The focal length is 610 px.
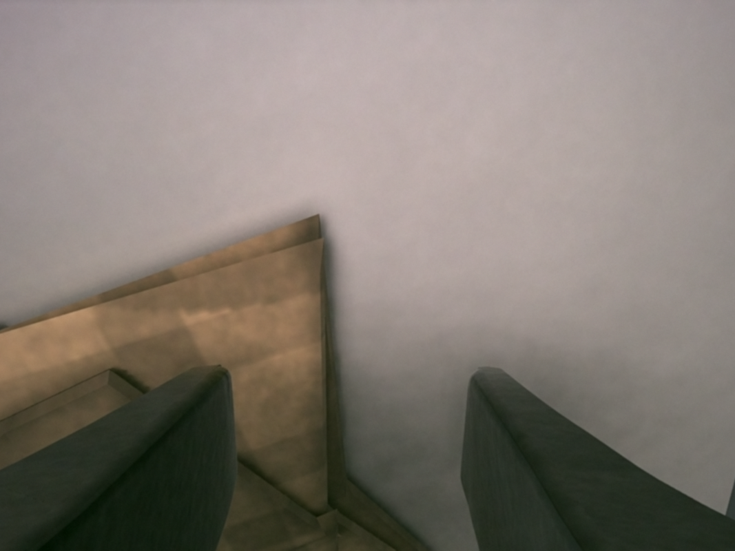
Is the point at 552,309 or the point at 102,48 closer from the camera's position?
the point at 102,48

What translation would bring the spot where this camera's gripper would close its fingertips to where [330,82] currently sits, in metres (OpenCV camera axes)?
(-0.003, -0.059, 0.005)

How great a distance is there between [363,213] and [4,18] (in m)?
0.064

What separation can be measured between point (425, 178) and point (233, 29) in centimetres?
4.4

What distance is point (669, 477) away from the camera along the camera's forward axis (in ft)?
0.706

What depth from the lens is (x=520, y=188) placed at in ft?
0.411

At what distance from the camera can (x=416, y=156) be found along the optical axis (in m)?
0.115

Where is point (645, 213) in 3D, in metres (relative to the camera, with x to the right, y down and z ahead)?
(0.064, -0.014, 0.138)

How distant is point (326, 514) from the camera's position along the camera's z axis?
15.4cm

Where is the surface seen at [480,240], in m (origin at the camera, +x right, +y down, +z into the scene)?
(0.025, -0.008, 0.131)

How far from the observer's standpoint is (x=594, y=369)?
0.549 feet

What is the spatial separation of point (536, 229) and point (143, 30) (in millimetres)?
86

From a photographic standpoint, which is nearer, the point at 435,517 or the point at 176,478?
the point at 176,478

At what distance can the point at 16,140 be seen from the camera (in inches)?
3.80

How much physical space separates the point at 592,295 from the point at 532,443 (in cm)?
9.2

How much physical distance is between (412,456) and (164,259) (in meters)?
0.092

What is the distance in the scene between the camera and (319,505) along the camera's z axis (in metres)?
0.155

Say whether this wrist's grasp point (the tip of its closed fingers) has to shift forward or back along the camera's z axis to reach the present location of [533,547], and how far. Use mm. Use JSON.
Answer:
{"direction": "back", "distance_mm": 38}

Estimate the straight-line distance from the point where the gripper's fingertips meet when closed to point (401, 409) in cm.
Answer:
6.0

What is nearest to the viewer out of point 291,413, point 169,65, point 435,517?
point 169,65

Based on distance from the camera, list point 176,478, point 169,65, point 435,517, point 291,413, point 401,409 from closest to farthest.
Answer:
1. point 176,478
2. point 169,65
3. point 291,413
4. point 401,409
5. point 435,517

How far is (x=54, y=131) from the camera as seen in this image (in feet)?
0.318

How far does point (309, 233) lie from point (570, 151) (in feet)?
0.183

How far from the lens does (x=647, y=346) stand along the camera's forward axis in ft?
0.548

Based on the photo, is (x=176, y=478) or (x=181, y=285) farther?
(x=181, y=285)

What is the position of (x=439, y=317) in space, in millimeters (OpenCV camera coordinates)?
(17, 10, 141)

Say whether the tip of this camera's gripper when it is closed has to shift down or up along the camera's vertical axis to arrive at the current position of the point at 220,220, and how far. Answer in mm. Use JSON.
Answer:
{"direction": "up", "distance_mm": 36}
